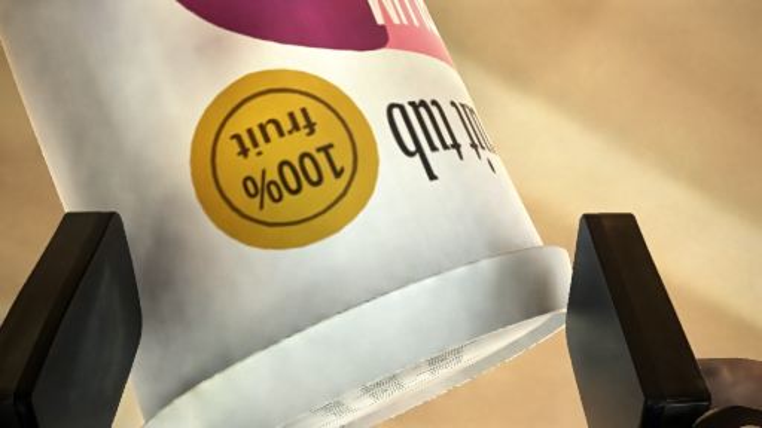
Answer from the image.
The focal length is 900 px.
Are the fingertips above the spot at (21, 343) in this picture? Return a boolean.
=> True.
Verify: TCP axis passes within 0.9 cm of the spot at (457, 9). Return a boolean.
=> False
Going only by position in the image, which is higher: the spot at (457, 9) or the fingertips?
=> The spot at (457, 9).
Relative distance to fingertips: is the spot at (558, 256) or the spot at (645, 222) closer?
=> The spot at (558, 256).
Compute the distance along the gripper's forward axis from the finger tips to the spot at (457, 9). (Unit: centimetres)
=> 10.1 cm.
